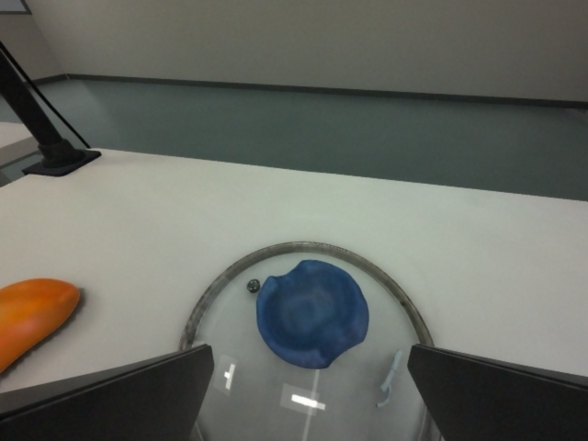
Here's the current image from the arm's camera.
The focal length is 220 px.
**Is it the spot at pixel (165, 159) or the spot at pixel (577, 370) that's farther from the camera?**
the spot at pixel (165, 159)

**How far off is the spot at pixel (379, 185) from whoever took this picture?**
0.306 meters

**quick check: the spot at pixel (41, 310) or the spot at pixel (203, 230) closer to cam?**
the spot at pixel (41, 310)

**nearer the camera? the spot at pixel (67, 268) or the spot at pixel (583, 316)**
the spot at pixel (583, 316)

**What is the distance between the spot at pixel (41, 310) and the spot at pixel (165, 159), measured point to point?**
0.263 meters

**Could you work out the distance between the spot at pixel (583, 316) and the spot at pixel (67, 268)?**
0.431 meters

**Distance of the spot at pixel (203, 230) relative to the spot at pixel (379, 185)?**
0.231 meters

